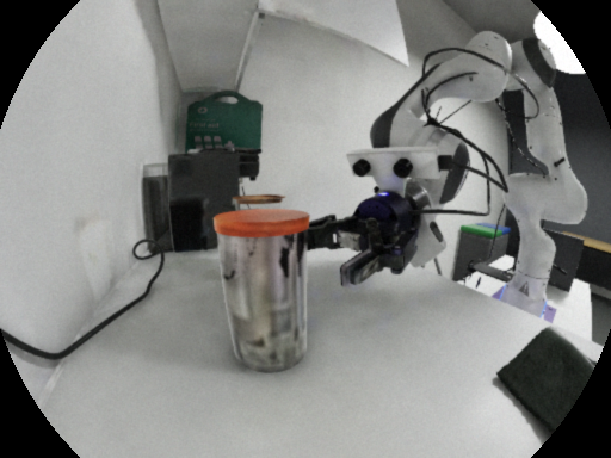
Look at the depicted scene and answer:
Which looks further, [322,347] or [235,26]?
[235,26]

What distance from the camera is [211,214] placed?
501mm

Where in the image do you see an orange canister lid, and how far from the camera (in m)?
(290,223), 0.145 m

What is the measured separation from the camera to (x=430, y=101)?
323 millimetres

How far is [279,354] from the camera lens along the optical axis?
6.41 inches

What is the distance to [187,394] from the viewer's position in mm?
127

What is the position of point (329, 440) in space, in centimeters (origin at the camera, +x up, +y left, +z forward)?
(-14.1, -1.6, 9.9)

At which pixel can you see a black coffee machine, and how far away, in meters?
(196, 192), 0.476 meters

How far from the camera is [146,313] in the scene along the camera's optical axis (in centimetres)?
22.8

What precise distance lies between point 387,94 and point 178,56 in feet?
4.37

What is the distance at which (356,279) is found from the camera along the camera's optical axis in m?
0.18

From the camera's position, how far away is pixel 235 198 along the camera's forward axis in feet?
1.22

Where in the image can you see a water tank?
[161, 235]

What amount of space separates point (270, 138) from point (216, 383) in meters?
1.12

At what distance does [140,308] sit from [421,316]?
0.38 metres

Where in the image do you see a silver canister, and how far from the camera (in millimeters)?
[266, 273], 146 millimeters

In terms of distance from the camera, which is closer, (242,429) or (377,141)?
(242,429)

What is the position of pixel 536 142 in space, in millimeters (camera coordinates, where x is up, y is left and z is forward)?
(200, -533, 279)

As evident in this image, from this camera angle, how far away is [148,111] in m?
0.43

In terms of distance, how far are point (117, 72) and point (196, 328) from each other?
44.8cm

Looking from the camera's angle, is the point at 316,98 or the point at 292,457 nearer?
the point at 292,457
